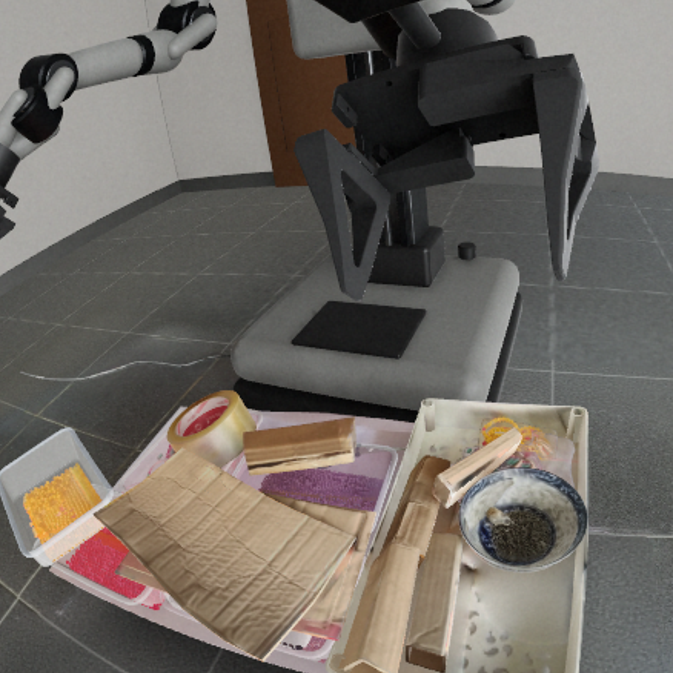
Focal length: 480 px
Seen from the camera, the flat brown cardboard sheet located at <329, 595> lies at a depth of 31.3 cm.
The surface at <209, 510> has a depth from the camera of 39.2 cm.
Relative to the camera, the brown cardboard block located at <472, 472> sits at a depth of 42.7 cm.
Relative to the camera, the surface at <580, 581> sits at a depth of 33.9 cm.
